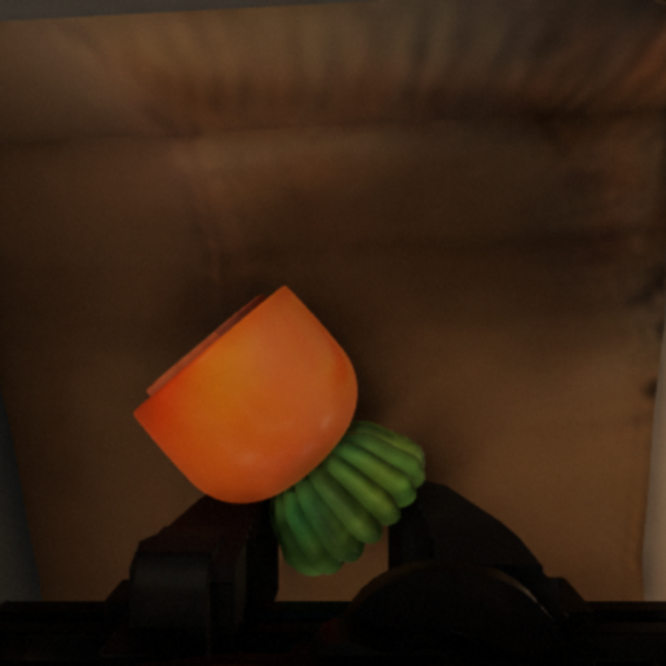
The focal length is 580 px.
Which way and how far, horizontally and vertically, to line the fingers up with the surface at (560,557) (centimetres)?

right: 5.4 centimeters / down: 1.1 centimeters

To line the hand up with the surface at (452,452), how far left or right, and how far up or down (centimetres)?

right: 2.7 centimeters / up: 1.6 centimeters

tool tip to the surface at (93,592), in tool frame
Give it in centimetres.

left: 6.0 centimeters / down: 2.0 centimeters / forward: 1.8 centimeters

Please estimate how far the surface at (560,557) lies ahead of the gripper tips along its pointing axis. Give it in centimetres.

1.6 centimeters

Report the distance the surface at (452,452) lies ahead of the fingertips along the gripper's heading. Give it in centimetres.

1.0 centimeters

